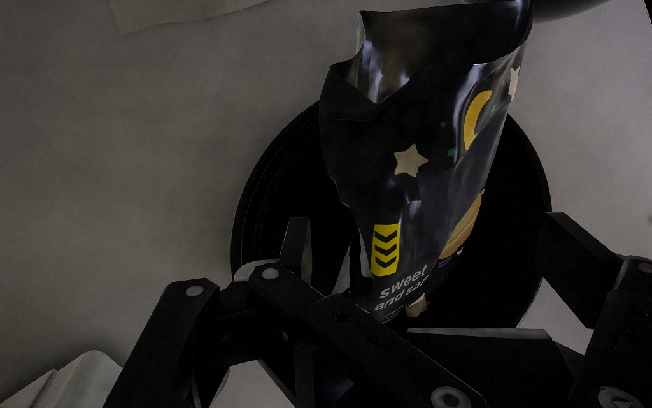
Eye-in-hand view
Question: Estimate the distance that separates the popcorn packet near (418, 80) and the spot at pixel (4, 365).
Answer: Around 27.7 centimeters.

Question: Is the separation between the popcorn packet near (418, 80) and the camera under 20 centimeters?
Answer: Yes.

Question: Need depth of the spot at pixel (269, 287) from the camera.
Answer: Around 10.8 centimeters.

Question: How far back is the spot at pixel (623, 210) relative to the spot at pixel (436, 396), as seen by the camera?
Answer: Around 26.1 centimeters.

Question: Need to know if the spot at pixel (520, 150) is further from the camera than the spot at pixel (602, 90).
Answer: No.

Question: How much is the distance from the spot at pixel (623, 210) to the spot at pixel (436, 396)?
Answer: Around 33.3 centimeters.

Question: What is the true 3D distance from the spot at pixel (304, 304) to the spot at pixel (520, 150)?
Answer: Around 18.9 centimeters.

